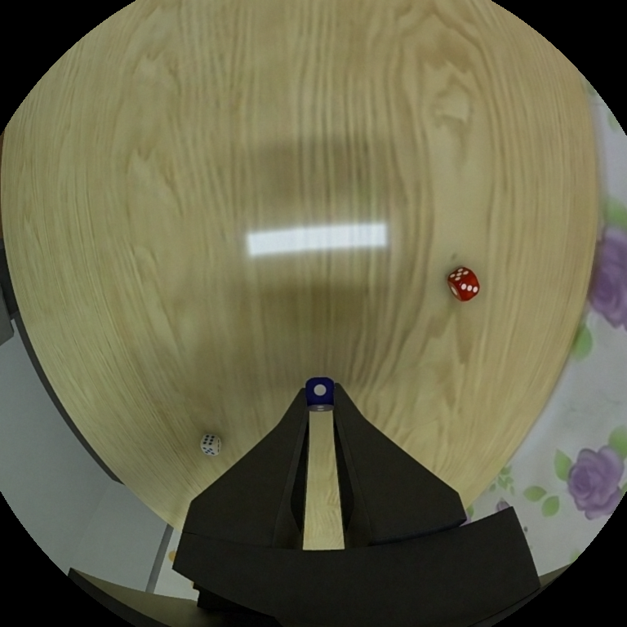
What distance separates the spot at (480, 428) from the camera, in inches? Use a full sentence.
The spot at (480, 428) sits 7.1 inches from the camera.

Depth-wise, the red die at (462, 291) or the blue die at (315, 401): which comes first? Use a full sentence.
Between the red die at (462, 291) and the blue die at (315, 401), the one closer to the camera is the blue die.

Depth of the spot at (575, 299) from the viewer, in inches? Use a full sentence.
Measured from the camera, the spot at (575, 299) is 5.0 inches away.

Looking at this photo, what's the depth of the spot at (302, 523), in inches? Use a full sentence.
The distance from the camera to the spot at (302, 523) is 2.8 inches.

